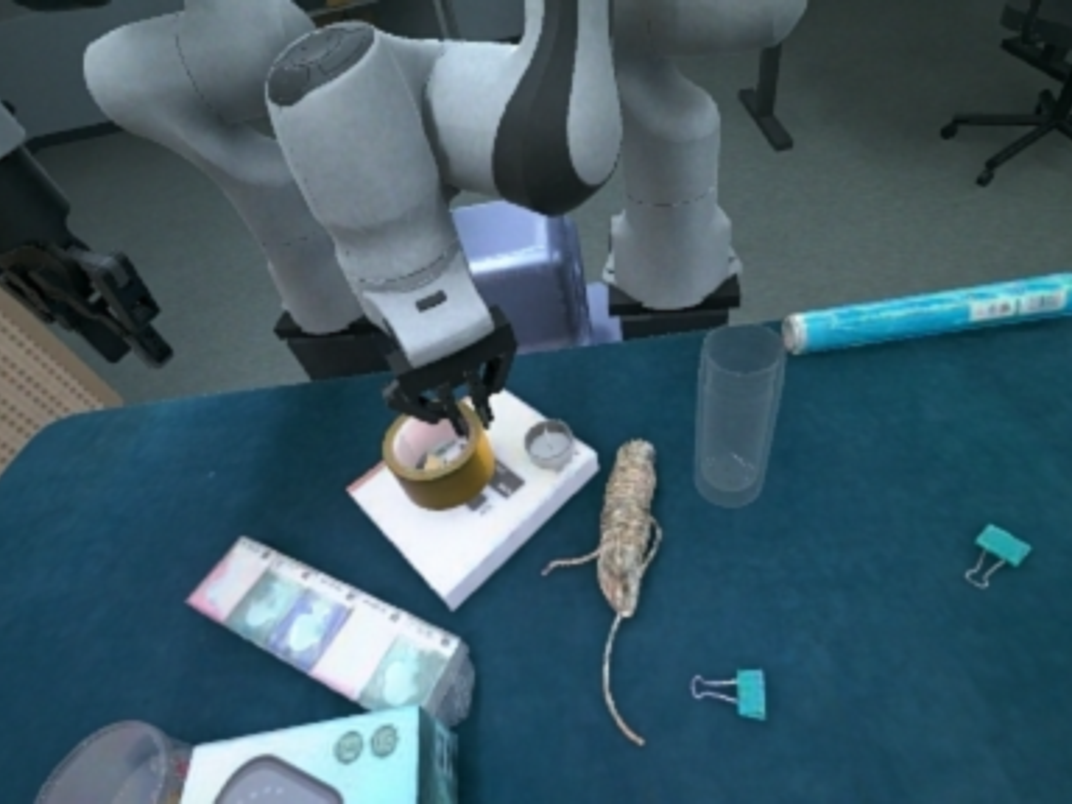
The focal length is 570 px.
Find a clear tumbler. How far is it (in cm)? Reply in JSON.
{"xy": [724, 456], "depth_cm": 49.9}
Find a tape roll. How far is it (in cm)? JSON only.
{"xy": [475, 475], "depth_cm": 56.0}
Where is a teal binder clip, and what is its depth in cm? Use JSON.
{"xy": [752, 685], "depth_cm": 44.4}
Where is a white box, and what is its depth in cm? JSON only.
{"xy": [462, 542], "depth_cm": 54.8}
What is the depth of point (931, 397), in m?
0.60
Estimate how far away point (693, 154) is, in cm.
61.3
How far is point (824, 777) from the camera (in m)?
0.41
